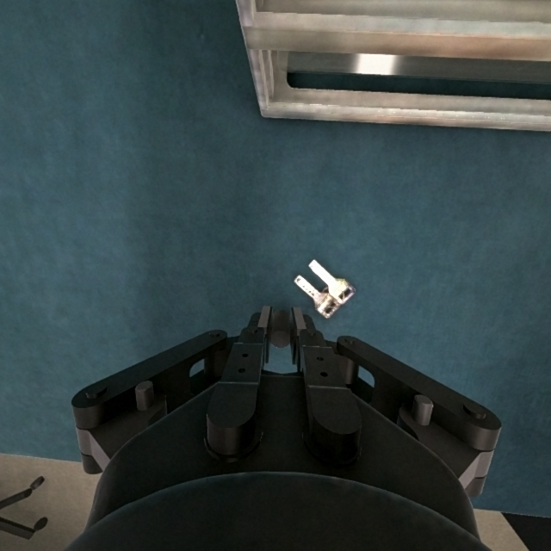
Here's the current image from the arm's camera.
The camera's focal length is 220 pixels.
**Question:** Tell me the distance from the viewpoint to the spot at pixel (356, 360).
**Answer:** 9.6 cm.

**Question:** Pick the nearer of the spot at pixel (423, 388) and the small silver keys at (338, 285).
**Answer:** The spot at pixel (423, 388).

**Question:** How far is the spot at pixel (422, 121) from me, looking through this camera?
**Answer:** 14.2 cm.

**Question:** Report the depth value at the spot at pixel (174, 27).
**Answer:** 13.9 cm.

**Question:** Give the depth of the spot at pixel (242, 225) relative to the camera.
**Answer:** 16.8 cm.

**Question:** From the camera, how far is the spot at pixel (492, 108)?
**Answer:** 13.8 cm.

